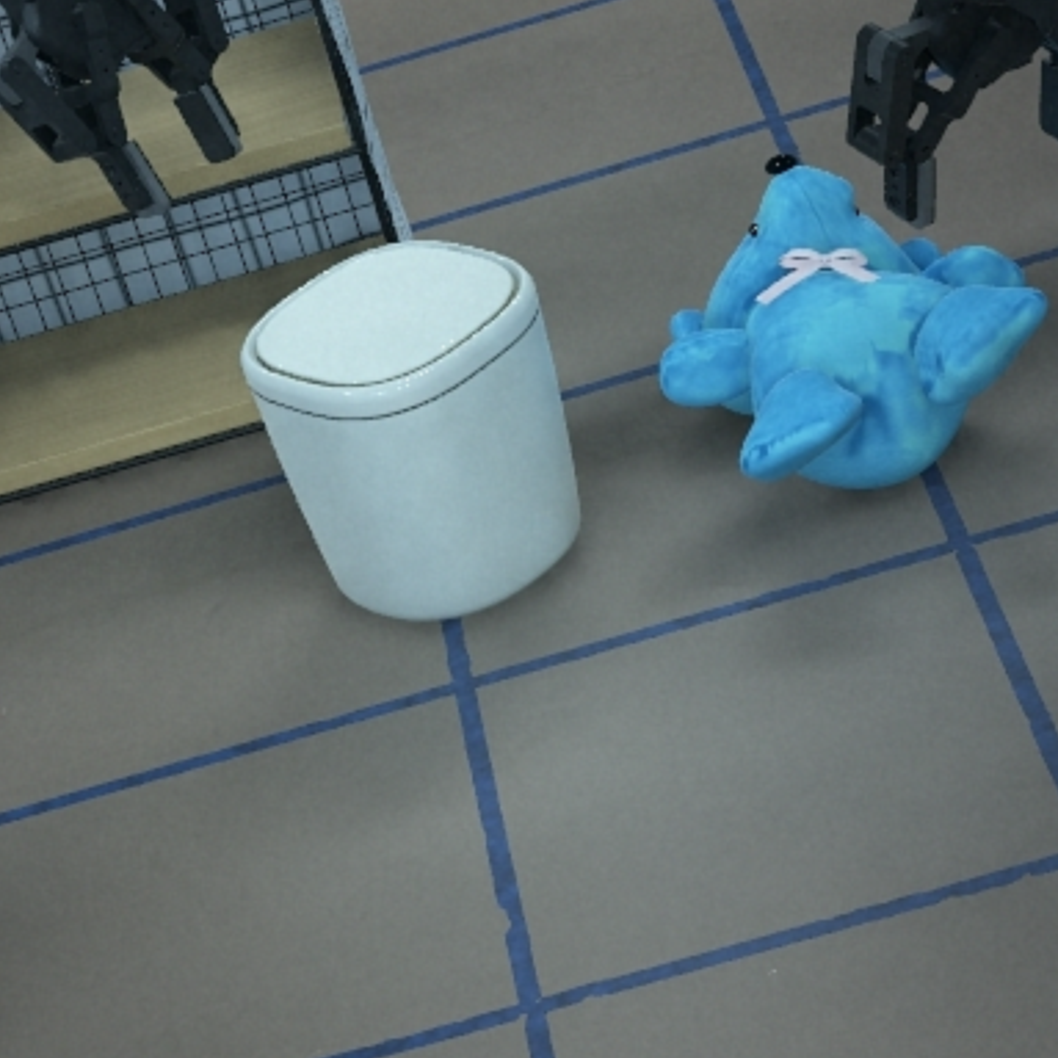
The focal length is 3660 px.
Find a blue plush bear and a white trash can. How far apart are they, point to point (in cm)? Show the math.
Blue plush bear: pixel (871, 371), depth ~ 170.3 cm
White trash can: pixel (354, 404), depth ~ 168.4 cm
Gap in the image plane ~ 24.1 cm
Depth gap = 170.3 - 168.4 = 1.9 cm
Distance = sqrt(gap in the image plane**2 + depth gap**2) = sqrt(24.1**2 + 1.9**2) = 24.2 cm
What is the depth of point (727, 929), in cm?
150.6
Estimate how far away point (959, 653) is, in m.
1.625
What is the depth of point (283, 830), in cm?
165.0
